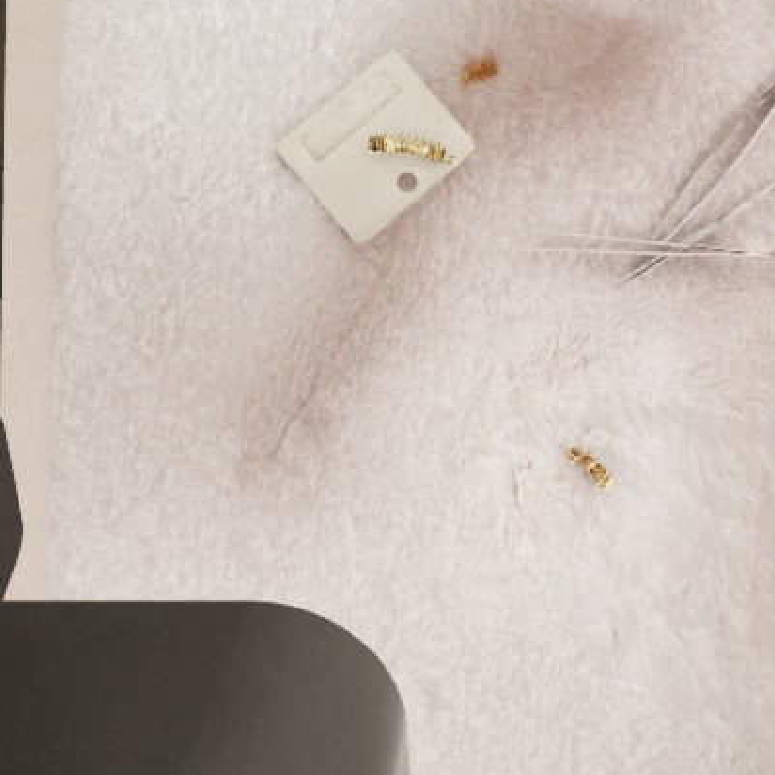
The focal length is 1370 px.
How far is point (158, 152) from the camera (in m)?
0.43
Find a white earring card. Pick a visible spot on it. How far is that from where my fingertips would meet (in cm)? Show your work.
Where the fingertips would meet: pixel (463, 467), depth ~ 13.4 cm
White earring card: pixel (333, 141), depth ~ 42.3 cm
Forward = object depth - fingertip depth = 42.3 - 13.4 = 28.9 cm
Right of the fingertips ~ -6.3 cm
Down from the fingertips ~ -8.5 cm
Straight-line distance = sqrt(forward**2 + right**2 + down**2) = sqrt(28.9**2 + (-6.3)**2 + (-8.5)**2) = 30.8 cm
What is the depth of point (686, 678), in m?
0.42
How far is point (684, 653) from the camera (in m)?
0.43
